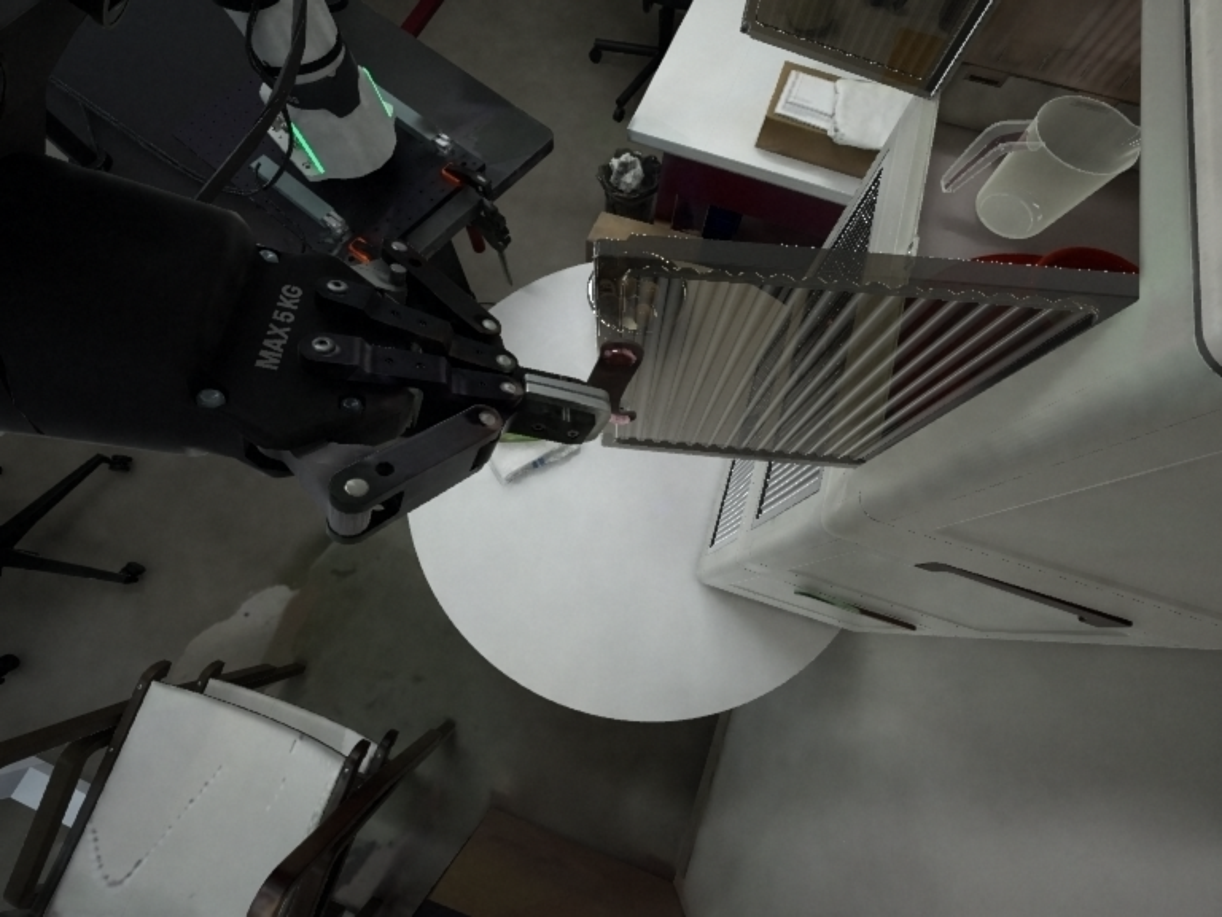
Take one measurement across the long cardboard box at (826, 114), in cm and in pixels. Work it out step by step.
True span: about 20.1 cm
Edge pixels: (812, 163), (838, 76)
Span in the image = sqrt((838 - 812)^2 + (163 - 76)^2) = 91 px
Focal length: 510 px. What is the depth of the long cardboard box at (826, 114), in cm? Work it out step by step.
Depth = focal length * true span / span in the image = 510 * 20.1 / 91 = 112.6 cm
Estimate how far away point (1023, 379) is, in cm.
21.4
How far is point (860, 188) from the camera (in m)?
0.605
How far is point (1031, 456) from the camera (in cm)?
20.8
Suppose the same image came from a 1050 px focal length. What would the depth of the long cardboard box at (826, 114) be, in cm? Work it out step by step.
Depth = focal length * true span / span in the image = 1050 * 20.1 / 91 = 231.9 cm
